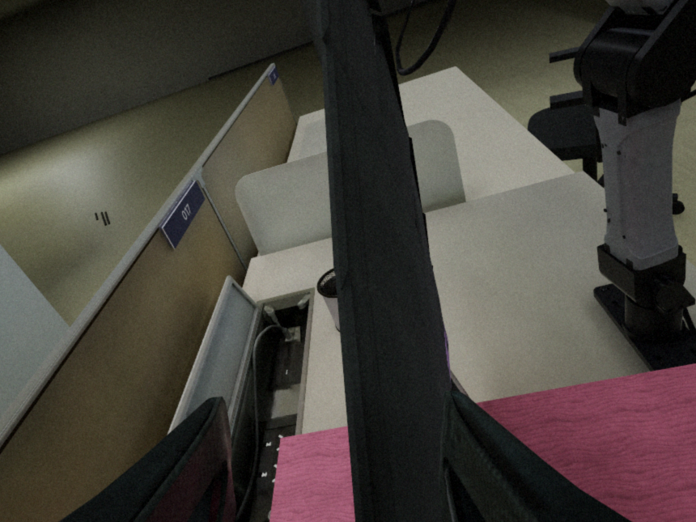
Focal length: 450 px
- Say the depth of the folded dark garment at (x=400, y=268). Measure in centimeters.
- The camera is separated from the folded dark garment at (x=400, y=268) by 18.9 cm.
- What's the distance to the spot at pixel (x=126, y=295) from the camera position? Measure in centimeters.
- The depth of the spot at pixel (x=126, y=295) is 70.9 cm.
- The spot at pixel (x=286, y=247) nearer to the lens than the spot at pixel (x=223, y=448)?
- no
